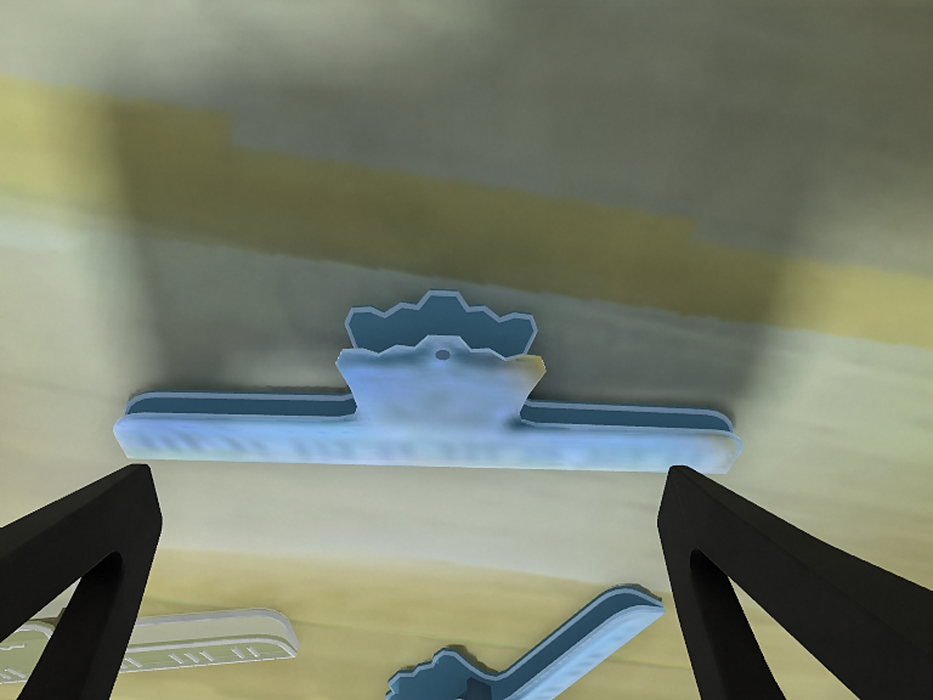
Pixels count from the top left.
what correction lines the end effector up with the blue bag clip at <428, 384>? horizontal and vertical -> 0.2 cm to the right, 0.8 cm up
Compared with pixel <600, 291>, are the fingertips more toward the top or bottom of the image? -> Bottom
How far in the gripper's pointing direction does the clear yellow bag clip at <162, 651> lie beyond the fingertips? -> Approx. 3.2 cm
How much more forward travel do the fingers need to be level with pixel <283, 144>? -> Approx. 3.9 cm
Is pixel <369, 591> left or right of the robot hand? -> Left
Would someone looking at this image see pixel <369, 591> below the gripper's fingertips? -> Yes
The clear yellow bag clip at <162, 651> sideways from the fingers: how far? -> 7.4 cm to the left
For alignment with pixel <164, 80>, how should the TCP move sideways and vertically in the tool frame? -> 4.4 cm to the left, 6.4 cm up
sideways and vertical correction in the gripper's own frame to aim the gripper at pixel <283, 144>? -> 2.4 cm to the left, 5.3 cm up
